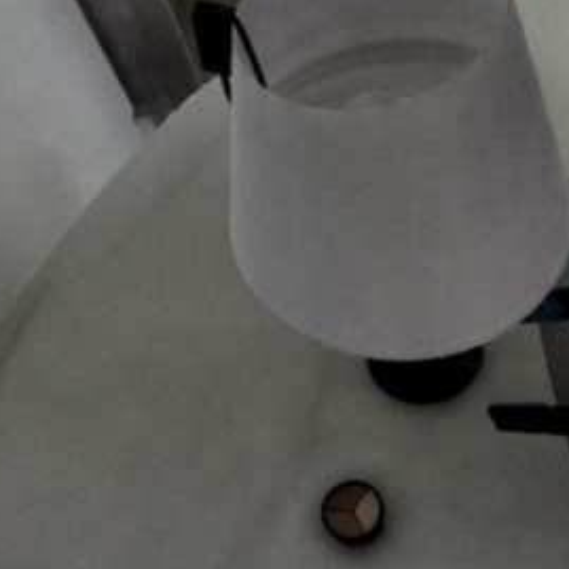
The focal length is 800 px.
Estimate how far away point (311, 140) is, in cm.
38.6
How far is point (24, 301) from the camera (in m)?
0.830
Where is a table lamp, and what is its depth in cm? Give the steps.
Pixel: (343, 261)
Edge pixels: (230, 212), (549, 116)
Size in pixels = sqrt((549 - 230)^2 + (212 - 116)^2) = 333 px
Real size: about 19.4 cm
Distance from the camera = focal length * real size / size in pixels = 800 * 19.4 / 333 = 46.6 cm
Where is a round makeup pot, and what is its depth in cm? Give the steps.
Pixel: (360, 508)
Edge pixels: (354, 480), (354, 547)
Size in pixels = 547 - 480 = 67 px
Real size: about 5.2 cm
Distance from the camera = focal length * real size / size in pixels = 800 * 5.2 / 67 = 62.1 cm
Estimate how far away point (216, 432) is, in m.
0.706
